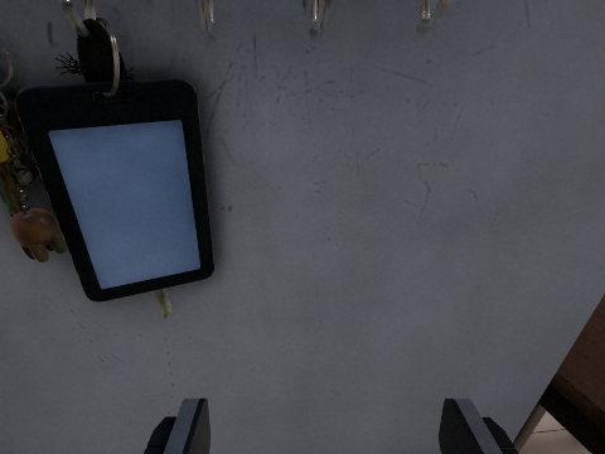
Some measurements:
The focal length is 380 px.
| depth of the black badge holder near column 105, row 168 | 16.5 centimetres |
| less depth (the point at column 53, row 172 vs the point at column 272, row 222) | the point at column 53, row 172 |
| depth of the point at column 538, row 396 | 34.7 centimetres |
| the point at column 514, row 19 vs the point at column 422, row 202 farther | the point at column 422, row 202 |
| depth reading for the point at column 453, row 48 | 17.2 centimetres |
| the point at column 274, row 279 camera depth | 23.4 centimetres |
